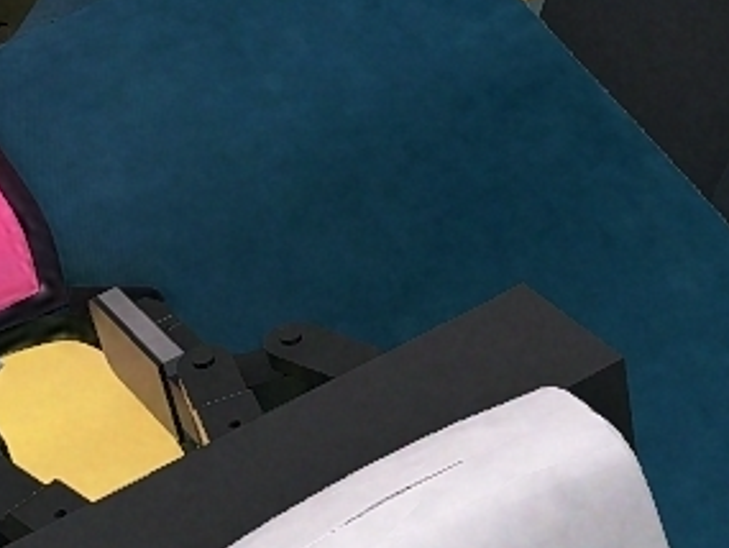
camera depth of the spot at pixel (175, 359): 16.0 in
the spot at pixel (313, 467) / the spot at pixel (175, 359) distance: 5.7 in
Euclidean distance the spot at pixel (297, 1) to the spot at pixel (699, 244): 7.2 in
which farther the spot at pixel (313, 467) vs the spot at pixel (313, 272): the spot at pixel (313, 272)
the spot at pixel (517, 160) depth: 28.4 in
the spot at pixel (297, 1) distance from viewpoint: 29.5 in
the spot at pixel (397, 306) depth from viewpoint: 26.8 in
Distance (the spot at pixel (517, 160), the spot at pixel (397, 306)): 3.2 in
